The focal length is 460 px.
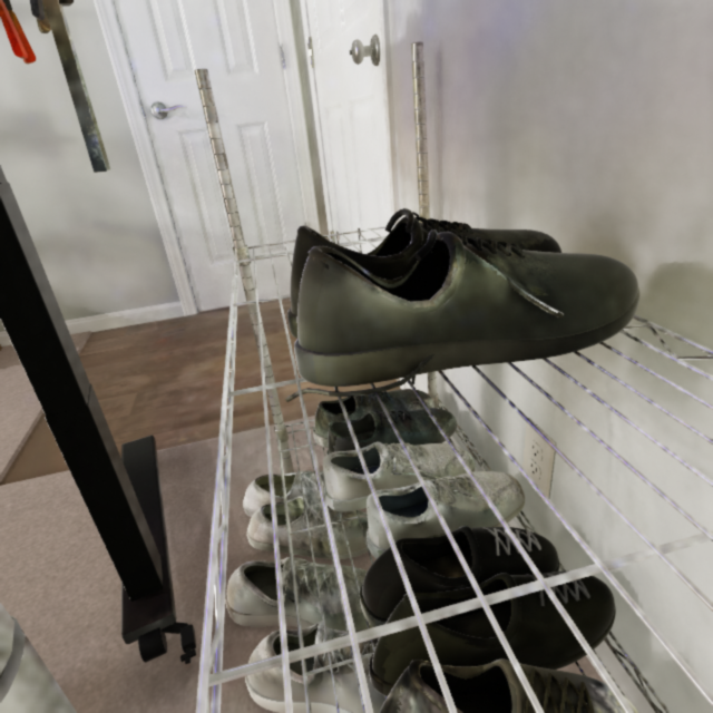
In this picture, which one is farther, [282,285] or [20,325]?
[282,285]

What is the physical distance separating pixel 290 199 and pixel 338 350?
2033 millimetres

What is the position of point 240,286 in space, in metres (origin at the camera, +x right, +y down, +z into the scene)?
(-0.593, -0.355, 2.354)

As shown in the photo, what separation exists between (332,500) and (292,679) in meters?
0.270

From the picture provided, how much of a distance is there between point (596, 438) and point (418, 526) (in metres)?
0.468

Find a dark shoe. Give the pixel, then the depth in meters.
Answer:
(457, 287), 0.347 meters

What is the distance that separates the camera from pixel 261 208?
2224mm

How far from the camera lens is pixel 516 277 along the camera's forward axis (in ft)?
1.224

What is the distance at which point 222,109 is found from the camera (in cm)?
201.1

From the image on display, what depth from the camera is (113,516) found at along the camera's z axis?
2.432 feet

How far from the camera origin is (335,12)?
56.58 inches

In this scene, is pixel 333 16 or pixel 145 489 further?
pixel 333 16

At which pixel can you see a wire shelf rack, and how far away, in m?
(210, 679), 0.192 m

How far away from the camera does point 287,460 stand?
1.126 metres

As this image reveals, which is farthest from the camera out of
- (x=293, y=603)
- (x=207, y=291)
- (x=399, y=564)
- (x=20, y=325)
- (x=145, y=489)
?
(x=207, y=291)

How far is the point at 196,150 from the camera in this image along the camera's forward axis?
2.054 metres

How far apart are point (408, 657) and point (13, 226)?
69.2cm

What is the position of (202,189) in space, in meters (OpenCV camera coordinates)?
(-0.710, -0.766, 2.125)

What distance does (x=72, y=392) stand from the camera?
0.648 metres
